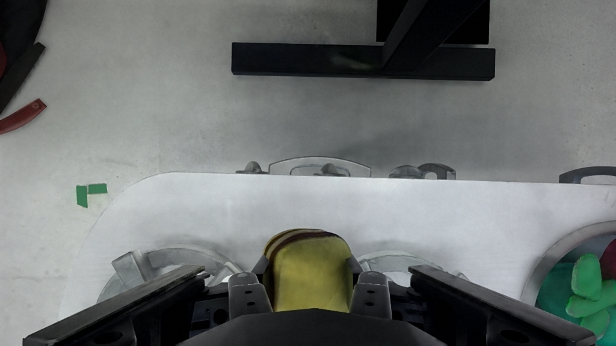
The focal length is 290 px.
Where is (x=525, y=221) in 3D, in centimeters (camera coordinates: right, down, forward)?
(17.6, 4.0, 23.4)

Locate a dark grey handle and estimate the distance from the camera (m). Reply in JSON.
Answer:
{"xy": [573, 178], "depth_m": 0.452}

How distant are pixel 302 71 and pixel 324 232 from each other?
555mm

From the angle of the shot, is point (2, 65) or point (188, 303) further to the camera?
point (2, 65)

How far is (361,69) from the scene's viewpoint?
25.72 inches

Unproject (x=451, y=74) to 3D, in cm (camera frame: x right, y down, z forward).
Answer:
(32.3, -22.3, 65.2)

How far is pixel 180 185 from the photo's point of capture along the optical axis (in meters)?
0.236

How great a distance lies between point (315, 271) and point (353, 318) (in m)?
0.111

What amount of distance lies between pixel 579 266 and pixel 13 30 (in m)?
1.043

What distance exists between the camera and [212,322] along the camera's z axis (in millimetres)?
112

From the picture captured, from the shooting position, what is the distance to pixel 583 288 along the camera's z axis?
0.202 m

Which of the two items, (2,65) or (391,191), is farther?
(2,65)

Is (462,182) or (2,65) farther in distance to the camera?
(2,65)

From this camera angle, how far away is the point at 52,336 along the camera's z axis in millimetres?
68

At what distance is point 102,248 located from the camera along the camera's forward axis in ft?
0.772

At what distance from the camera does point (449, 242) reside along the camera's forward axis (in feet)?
0.768

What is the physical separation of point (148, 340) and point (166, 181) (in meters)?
0.164

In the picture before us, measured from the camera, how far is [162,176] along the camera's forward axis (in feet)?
0.775
